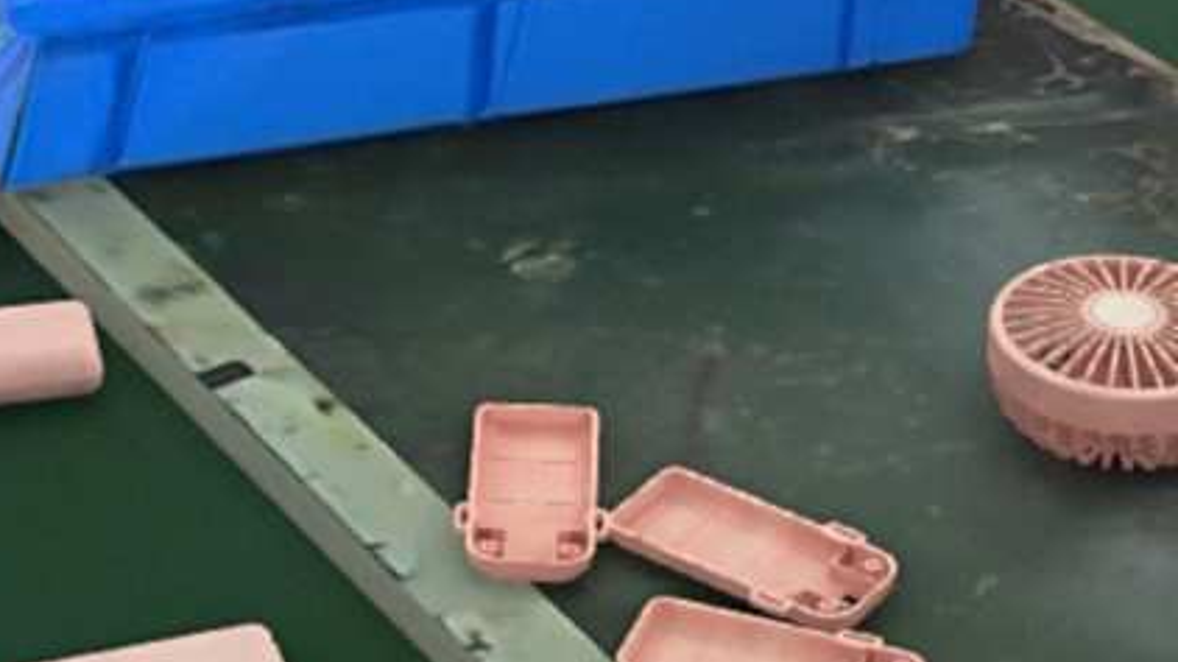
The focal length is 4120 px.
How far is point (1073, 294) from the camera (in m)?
1.422
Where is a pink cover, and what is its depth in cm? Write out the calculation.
Pixel: (526, 490)
Edges: (468, 493), (594, 493)
Apparent size = 594 - 468 = 126 px
True size ~ 4.3 cm
Distance from the camera = focal length * true size / apparent size = 4120 * 4.3 / 126 = 140.6 cm
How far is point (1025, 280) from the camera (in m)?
1.436
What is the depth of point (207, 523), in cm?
142.7
